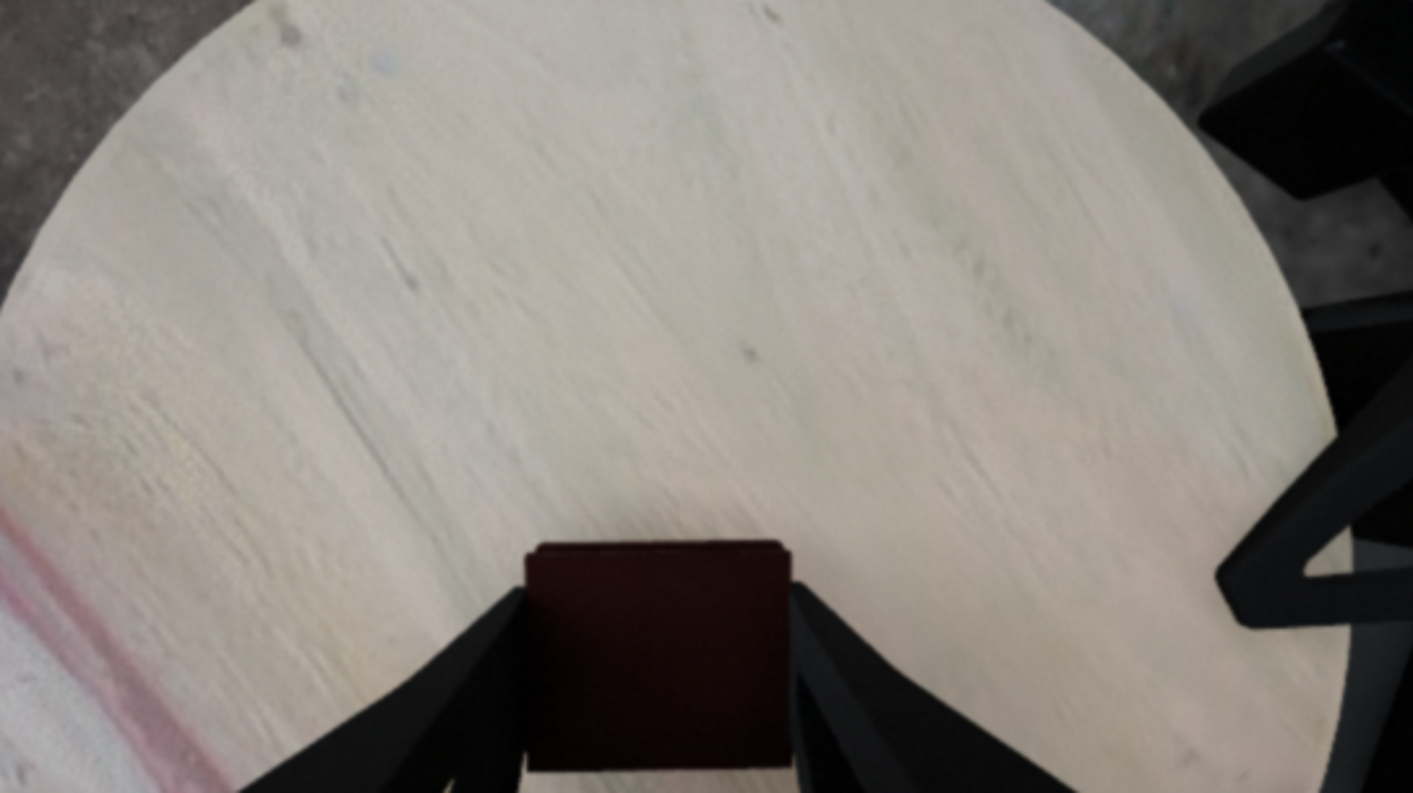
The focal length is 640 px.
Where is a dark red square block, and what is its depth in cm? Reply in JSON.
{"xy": [663, 687], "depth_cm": 10.5}
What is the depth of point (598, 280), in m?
0.141
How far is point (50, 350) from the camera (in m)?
0.139
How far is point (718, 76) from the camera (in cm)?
14.1
